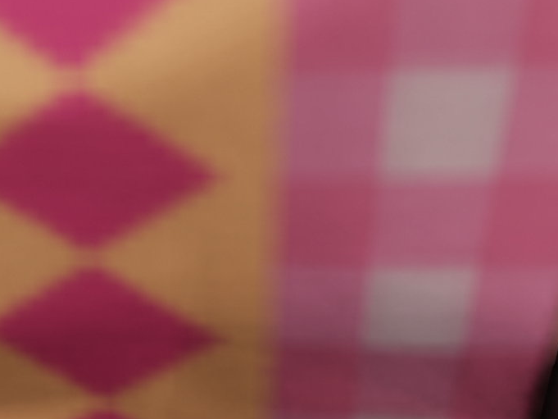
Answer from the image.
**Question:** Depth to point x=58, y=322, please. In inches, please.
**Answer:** About 3.4 inches.

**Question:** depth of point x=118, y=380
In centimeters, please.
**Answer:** 9.0 centimeters or so.

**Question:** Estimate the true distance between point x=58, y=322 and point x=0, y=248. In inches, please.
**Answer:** My estimate is 0.4 inches.

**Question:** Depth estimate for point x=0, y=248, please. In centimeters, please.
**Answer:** I'd say 8.1 centimeters.

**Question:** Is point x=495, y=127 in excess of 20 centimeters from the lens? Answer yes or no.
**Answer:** No

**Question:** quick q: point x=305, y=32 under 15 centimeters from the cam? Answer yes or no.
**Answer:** Yes

